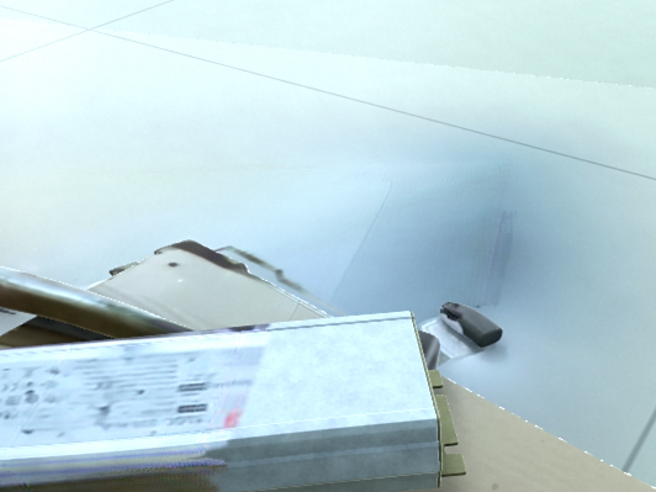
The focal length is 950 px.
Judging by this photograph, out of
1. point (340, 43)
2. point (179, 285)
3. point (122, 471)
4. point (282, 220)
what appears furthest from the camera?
point (340, 43)

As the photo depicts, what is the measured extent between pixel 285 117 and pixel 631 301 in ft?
1.018

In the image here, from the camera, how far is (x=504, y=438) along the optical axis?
1.342 ft

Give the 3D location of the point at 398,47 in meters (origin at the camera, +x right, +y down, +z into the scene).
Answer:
(0.064, -0.180, 0.871)

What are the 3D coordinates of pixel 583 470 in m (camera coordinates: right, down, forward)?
(0.106, 0.093, 0.394)

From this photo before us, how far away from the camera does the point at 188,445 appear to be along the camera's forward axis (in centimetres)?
33.0

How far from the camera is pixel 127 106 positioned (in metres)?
0.733

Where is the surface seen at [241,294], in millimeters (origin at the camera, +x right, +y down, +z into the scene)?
(-45, 25, 493)

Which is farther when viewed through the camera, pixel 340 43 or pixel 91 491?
pixel 340 43

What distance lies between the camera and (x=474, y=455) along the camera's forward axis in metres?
0.399

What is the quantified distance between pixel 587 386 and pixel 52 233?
31.7 cm

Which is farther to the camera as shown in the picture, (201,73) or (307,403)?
(201,73)

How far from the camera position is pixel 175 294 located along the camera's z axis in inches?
19.12

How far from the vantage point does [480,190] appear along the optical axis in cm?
63.0

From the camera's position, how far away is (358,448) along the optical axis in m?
0.335

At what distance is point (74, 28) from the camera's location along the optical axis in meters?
0.889

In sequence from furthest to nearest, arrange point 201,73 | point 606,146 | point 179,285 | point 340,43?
point 340,43 → point 201,73 → point 606,146 → point 179,285

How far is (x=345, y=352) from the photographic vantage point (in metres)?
0.366

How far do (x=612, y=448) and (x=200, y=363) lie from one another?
188mm

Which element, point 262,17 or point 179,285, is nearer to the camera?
point 179,285

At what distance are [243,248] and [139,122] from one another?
0.200 metres

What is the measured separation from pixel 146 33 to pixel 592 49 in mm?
411

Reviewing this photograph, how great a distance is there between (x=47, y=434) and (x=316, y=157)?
366 millimetres
